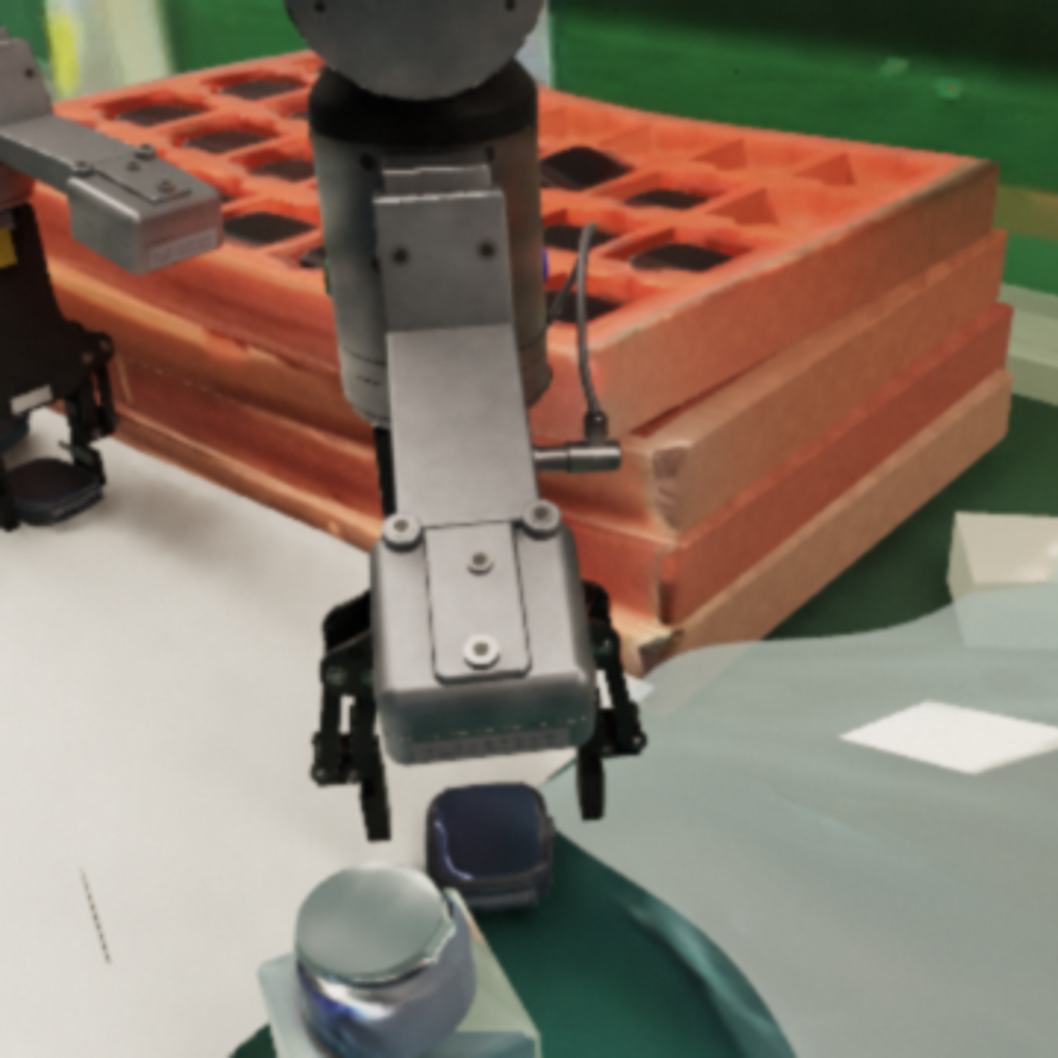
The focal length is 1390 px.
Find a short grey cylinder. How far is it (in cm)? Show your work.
Pixel: (395, 1000)
Edges: (297, 959), (473, 959)
Span in the image = 473 - 297 = 176 px
Actual span ≈ 3.8 cm
Distance from the camera = focal length · actual span / span in the image = 1390 · 3.8 / 176 = 30.0 cm
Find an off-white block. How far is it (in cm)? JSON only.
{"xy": [988, 536], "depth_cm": 63.6}
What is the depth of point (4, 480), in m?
0.653
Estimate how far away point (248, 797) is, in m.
0.501
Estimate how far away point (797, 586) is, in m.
0.620
